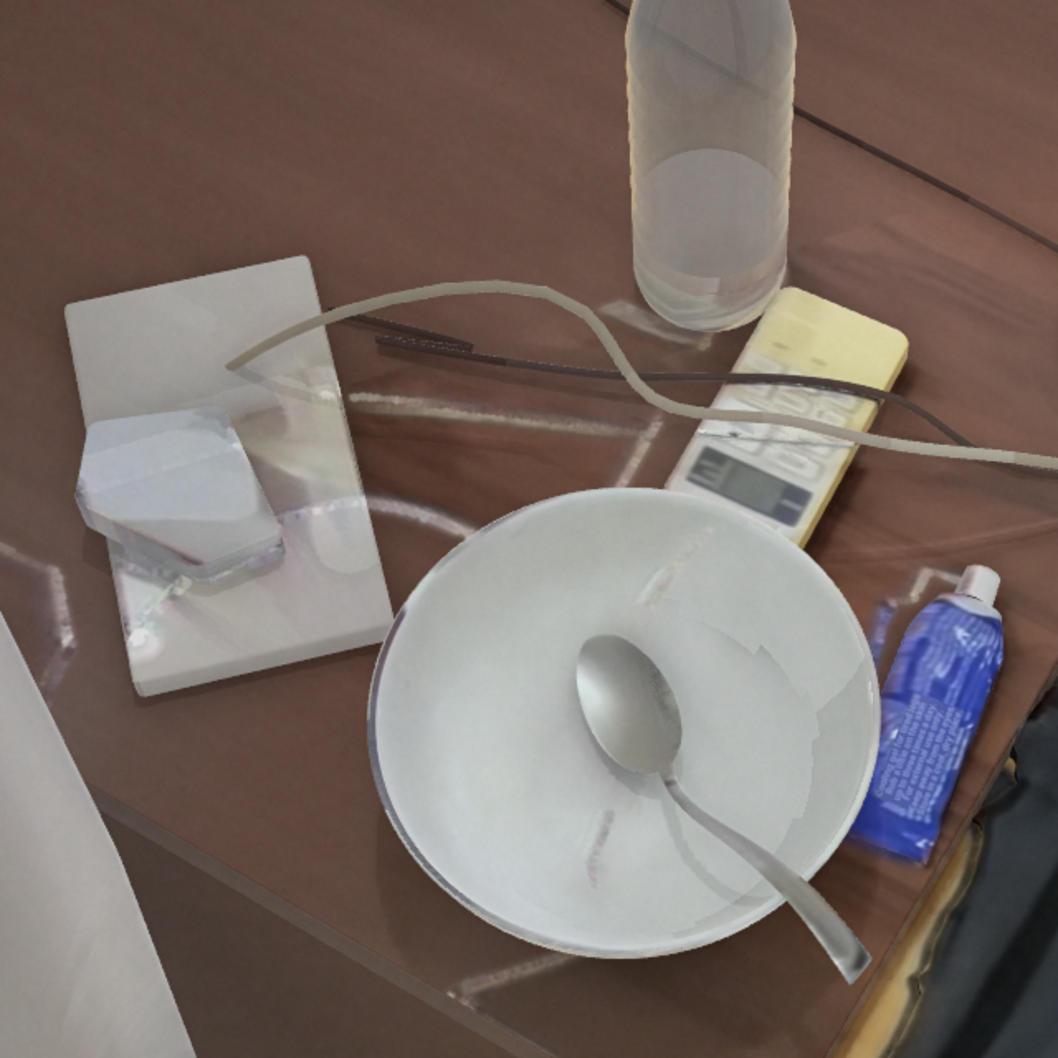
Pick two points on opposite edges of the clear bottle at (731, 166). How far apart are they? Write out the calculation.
Actual size ≈ 6.0 cm
Endpoints: (629, 166), (790, 166)
Apparent size = 790 - 629 = 161 px
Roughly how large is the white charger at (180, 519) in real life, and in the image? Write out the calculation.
Actual size ≈ 7.1 cm
Endpoints: (139, 416), (206, 585)
Apparent size = √((206 - 139)² + (585 - 416)²) = 182 px
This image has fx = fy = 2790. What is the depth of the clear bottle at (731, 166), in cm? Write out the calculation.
Depth = focal length × actual size / apparent size = 2790 × 6.0 / 161 = 104.0 cm
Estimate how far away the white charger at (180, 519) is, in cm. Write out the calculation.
Depth = focal length × actual size / apparent size = 2790 × 7.1 / 182 = 108.8 cm
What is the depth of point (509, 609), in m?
1.009
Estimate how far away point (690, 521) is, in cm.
100.1
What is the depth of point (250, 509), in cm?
102.5
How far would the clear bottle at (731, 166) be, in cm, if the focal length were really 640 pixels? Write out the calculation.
Depth = focal length × actual size / apparent size = 640 × 6.0 / 161 = 23.9 cm
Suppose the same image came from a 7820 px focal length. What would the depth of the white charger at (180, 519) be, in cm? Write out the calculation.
Depth = focal length × actual size / apparent size = 7820 × 7.1 / 182 = 305.1 cm
